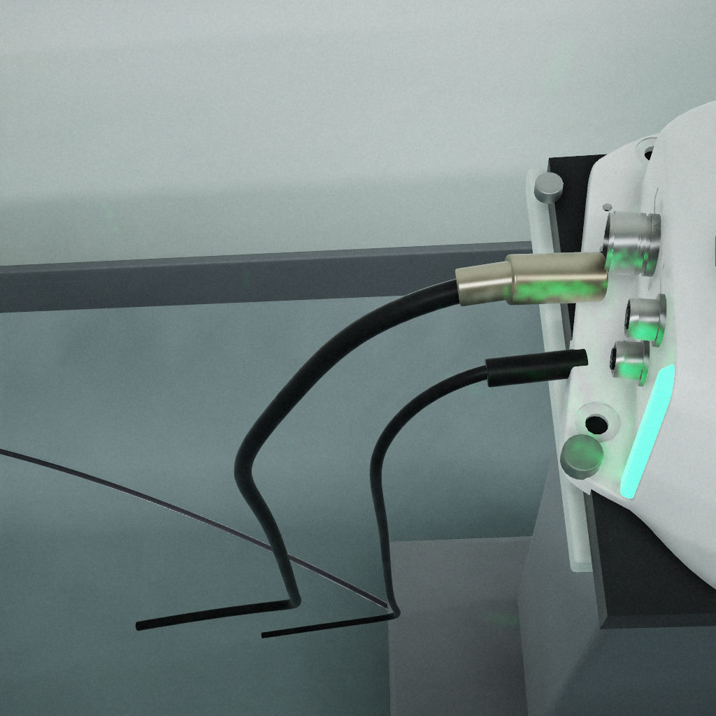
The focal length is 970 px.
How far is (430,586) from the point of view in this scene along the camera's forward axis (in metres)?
0.98

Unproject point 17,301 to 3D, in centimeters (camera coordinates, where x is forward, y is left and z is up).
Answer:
(119.0, 41.7, 7.0)

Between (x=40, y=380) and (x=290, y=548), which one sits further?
(x=40, y=380)

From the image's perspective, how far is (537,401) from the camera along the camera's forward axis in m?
1.10

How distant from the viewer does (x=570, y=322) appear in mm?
393

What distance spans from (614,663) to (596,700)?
0.465 feet

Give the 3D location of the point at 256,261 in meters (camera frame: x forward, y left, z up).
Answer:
(1.113, 0.116, 0.110)

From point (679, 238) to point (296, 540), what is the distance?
0.78 metres

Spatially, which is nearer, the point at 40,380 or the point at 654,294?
the point at 654,294

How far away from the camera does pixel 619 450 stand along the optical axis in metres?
0.36

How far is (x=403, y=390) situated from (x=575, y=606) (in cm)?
56.8

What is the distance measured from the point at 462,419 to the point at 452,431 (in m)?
0.02

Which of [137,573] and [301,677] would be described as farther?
[137,573]

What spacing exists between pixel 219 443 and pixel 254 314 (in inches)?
6.75

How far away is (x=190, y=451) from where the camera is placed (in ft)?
3.63

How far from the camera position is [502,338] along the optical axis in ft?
3.73

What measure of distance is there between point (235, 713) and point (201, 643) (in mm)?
80

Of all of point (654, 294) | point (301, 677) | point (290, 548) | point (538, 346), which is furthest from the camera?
point (538, 346)

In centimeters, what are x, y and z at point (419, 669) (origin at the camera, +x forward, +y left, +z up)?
(94.8, -6.0, -30.4)

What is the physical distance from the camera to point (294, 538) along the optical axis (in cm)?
104.6

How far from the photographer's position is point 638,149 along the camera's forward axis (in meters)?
0.43

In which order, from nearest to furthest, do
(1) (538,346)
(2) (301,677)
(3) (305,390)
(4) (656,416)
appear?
(4) (656,416) < (3) (305,390) < (2) (301,677) < (1) (538,346)

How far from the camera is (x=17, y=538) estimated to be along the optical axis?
1.07m
